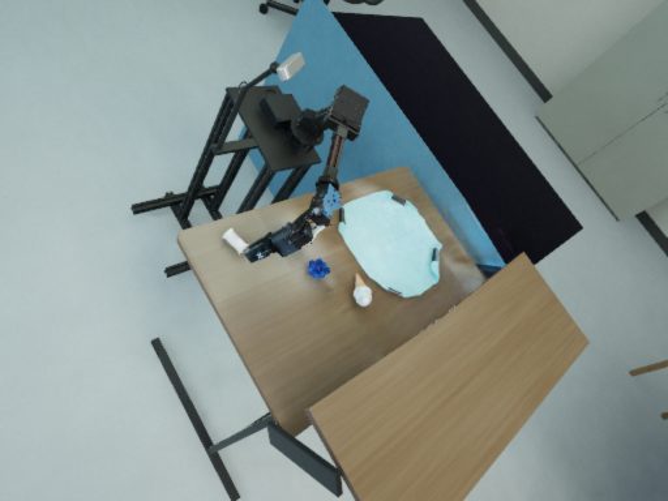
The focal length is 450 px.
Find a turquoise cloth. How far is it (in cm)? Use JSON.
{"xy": [403, 247], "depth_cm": 123.4}
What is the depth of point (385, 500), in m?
0.73
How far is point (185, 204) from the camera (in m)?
1.68
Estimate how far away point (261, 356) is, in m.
0.89
